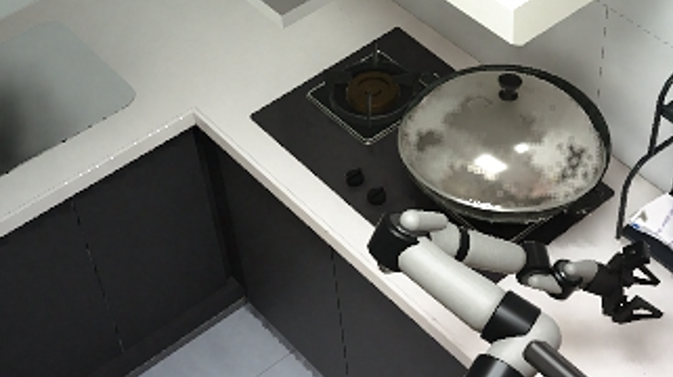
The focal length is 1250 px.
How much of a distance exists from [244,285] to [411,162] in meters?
1.173

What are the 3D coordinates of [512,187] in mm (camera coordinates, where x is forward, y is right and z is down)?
(2350, 332, -2)

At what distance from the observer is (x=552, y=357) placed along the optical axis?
169.5 centimetres

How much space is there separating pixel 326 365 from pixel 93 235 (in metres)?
0.677

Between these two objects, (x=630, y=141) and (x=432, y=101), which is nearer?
(x=432, y=101)

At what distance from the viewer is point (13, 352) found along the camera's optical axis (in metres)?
3.119

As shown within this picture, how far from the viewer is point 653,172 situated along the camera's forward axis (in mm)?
2664

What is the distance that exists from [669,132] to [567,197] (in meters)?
0.319

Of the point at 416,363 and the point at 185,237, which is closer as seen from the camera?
the point at 416,363

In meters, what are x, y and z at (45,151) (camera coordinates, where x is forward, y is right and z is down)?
(2.901, -0.668, -0.084)

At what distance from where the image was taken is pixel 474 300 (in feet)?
6.266

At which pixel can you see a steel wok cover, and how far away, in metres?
[554,147], 2.374 metres

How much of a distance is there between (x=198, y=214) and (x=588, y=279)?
1372 mm

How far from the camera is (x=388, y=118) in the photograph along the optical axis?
2849mm

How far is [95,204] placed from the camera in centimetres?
301.2

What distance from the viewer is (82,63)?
10.186 feet

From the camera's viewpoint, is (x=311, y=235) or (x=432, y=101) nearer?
(x=432, y=101)

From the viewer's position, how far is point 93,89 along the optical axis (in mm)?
3038
